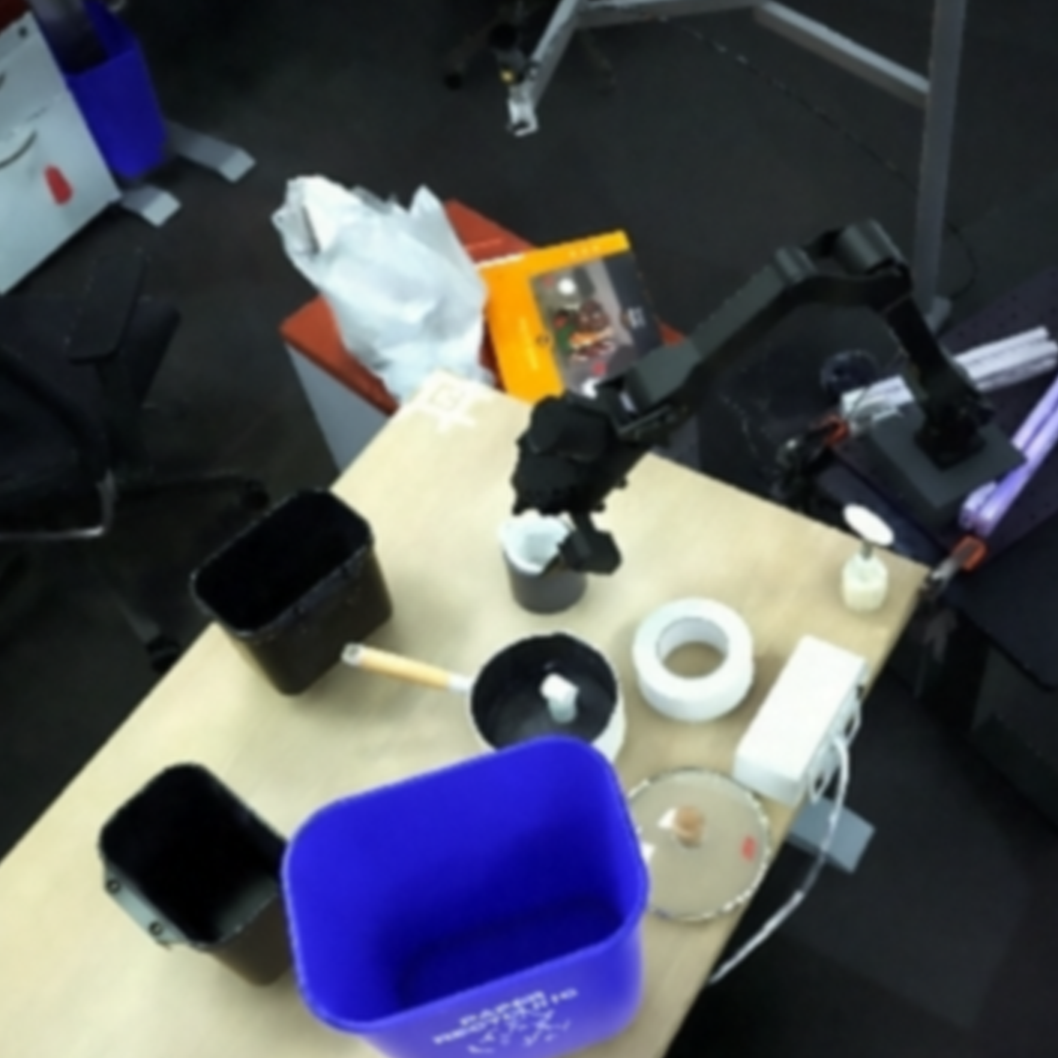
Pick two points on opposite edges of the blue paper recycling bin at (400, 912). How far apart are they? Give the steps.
Actual span ≈ 29.1 cm
Opposite edges: (297, 976), (647, 867)
Span in pixels = √((647 - 297)² + (976 - 867)²) = 367 px
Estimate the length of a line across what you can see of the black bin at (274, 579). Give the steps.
Actual span ≈ 19.6 cm
Opposite edges: (234, 644), (371, 530)
Span in pixels = √((371 - 234)² + (644 - 530)²) = 178 px
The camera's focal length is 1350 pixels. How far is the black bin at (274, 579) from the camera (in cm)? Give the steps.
Distance = focal length · actual span / span in pixels = 1350 · 19.6 / 178 = 148.7 cm
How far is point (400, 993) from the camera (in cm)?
135.6
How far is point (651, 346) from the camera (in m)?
2.051
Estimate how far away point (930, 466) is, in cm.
166.4
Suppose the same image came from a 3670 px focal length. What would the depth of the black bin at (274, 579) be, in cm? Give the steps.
Distance = focal length · actual span / span in pixels = 3670 · 19.6 / 178 = 404.1 cm
